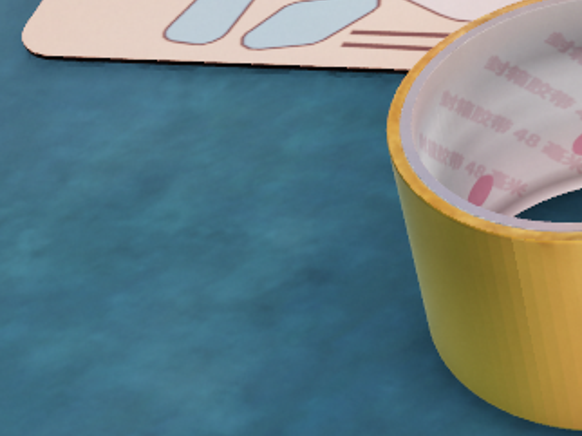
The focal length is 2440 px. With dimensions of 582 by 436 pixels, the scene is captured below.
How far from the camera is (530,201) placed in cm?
57.5

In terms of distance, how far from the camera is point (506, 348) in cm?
50.8

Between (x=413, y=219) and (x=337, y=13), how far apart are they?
0.153m

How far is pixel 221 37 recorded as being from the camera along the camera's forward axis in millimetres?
658

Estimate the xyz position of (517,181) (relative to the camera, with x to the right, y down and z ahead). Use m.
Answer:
(0.053, -0.008, 0.571)

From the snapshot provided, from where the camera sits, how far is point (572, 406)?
509 mm

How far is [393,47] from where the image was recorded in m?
0.637

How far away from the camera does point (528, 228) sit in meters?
0.486

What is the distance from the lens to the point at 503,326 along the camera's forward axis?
50.4 cm

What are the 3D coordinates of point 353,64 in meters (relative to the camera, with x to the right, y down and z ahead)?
(0.016, -0.040, 0.635)

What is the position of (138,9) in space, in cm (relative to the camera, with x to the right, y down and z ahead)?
(-4.2, -5.7, 67.8)

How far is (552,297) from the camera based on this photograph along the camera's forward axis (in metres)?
0.491

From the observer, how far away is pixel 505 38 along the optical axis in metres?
0.548
